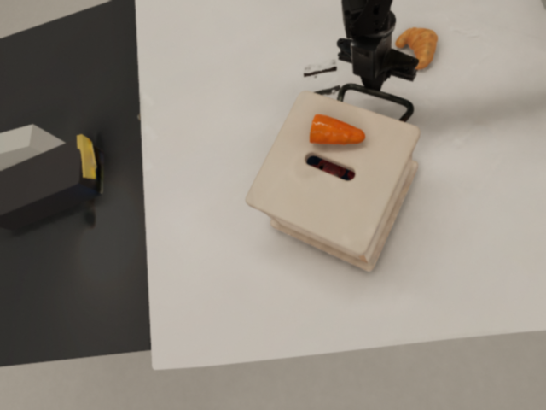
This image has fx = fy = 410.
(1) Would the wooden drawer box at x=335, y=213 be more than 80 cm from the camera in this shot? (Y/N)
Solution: N.
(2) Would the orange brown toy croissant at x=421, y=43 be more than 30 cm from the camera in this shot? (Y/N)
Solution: Y.
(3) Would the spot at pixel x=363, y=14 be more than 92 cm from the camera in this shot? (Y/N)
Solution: N.
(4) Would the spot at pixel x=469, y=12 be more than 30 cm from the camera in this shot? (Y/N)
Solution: Y.
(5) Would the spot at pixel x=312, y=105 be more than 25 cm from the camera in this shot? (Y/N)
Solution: Y.
